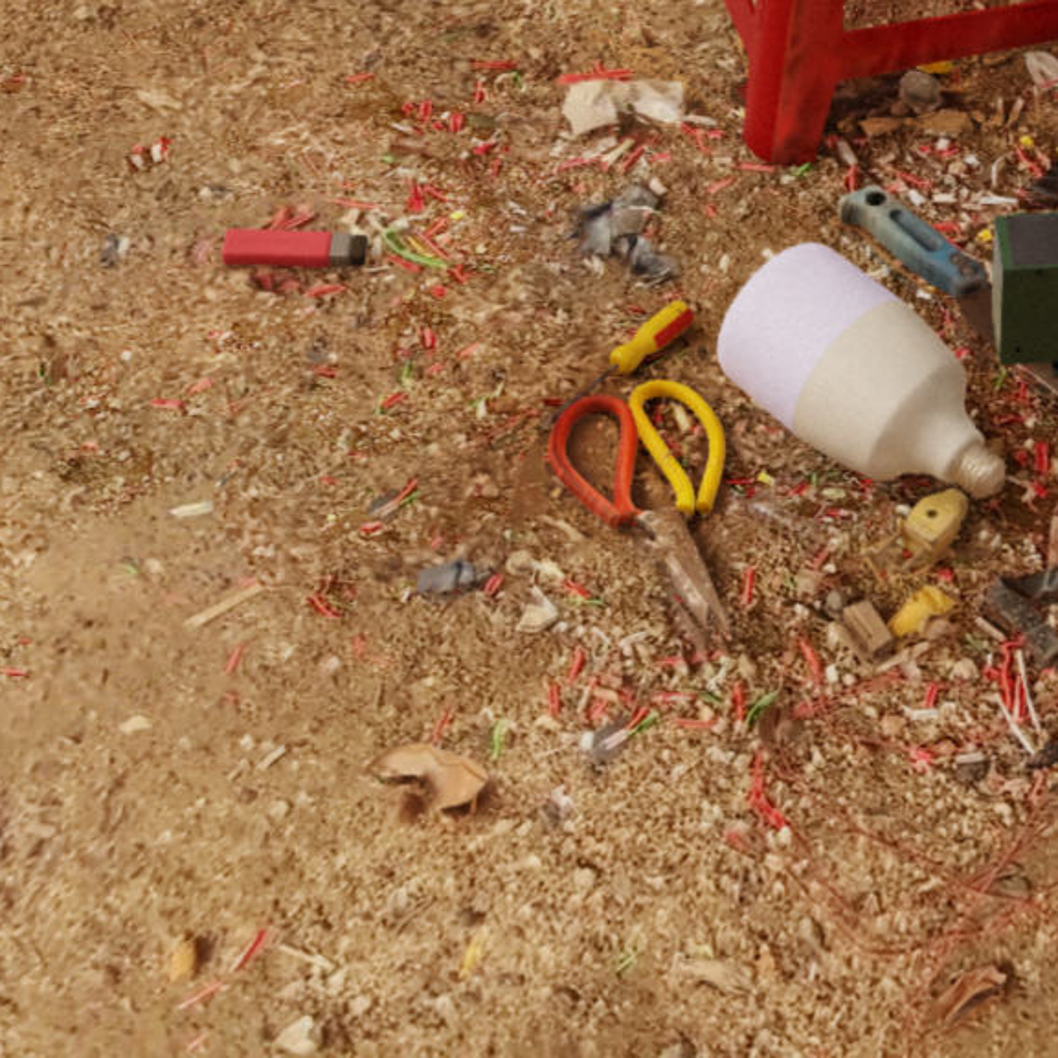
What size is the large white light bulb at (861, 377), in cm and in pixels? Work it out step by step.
Physical size ≈ 18.0 cm
Edge pixels: (743, 288), (1002, 483)
Apparent size = √((1002 − 743)² + (483 − 288)²) = 324 px
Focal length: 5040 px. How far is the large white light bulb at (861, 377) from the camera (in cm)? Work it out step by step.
Distance = focal length × physical size / apparent size = 5040 × 18.0 / 324 = 280.0 cm
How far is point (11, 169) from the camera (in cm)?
303.3
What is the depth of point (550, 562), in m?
2.78
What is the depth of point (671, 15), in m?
3.11
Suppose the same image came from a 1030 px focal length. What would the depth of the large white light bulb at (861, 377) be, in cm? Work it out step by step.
Distance = focal length × physical size / apparent size = 1030 × 18.0 / 324 = 57.2 cm
